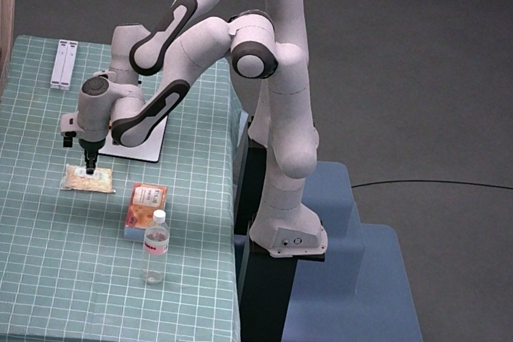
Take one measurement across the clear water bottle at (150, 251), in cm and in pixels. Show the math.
Actual size ≈ 6.5 cm
Opposite edges: (142, 250), (167, 253)
Size in the image = √((167 − 142)² + (253 − 250)²) = 25 px
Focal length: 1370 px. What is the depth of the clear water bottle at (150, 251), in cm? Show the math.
Depth = focal length × actual size ÷ size in the image = 1370 × 6.5 ÷ 25 = 356.2 cm
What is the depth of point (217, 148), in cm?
421.1
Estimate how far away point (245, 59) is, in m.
3.42
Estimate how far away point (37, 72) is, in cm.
439.7
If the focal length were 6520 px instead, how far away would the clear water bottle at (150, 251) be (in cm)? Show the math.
Depth = focal length × actual size ÷ size in the image = 6520 × 6.5 ÷ 25 = 1695.2 cm
